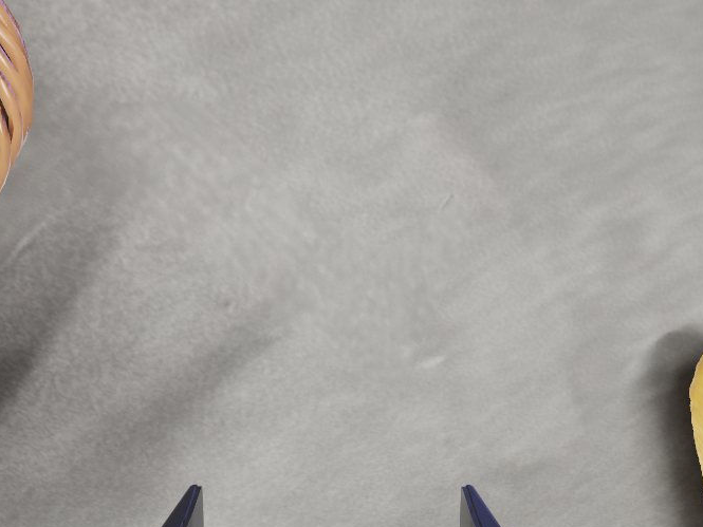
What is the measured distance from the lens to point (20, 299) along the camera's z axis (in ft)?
0.949

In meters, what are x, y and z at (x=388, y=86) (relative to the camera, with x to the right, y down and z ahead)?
(0.012, -0.057, 0.249)

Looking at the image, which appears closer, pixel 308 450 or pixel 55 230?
pixel 55 230

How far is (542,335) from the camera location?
303 millimetres

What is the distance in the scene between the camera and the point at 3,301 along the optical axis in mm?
290

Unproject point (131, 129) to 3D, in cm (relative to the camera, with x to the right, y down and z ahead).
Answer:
(-7.3, -4.5, 25.5)

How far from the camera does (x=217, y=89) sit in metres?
0.249

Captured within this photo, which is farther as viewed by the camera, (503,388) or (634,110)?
(503,388)

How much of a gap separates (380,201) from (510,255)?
0.053 metres

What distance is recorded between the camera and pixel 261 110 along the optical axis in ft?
0.830

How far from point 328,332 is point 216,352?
0.045 m

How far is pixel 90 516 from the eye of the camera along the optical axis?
0.351 m

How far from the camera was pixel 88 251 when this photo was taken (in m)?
0.279

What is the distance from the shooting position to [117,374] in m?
0.309

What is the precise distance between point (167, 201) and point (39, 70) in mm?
59

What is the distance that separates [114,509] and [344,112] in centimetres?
21.4

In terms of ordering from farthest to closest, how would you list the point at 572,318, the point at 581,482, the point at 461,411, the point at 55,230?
the point at 581,482 > the point at 461,411 > the point at 572,318 > the point at 55,230

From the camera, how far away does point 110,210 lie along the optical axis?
27.1 cm

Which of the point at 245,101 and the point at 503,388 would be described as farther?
the point at 503,388

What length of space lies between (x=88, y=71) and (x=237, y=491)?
0.194 meters

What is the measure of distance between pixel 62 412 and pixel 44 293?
2.33 inches

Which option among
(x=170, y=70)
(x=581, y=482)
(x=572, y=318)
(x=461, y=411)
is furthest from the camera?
(x=581, y=482)

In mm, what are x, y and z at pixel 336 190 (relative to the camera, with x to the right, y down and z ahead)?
(-5, -25, 269)
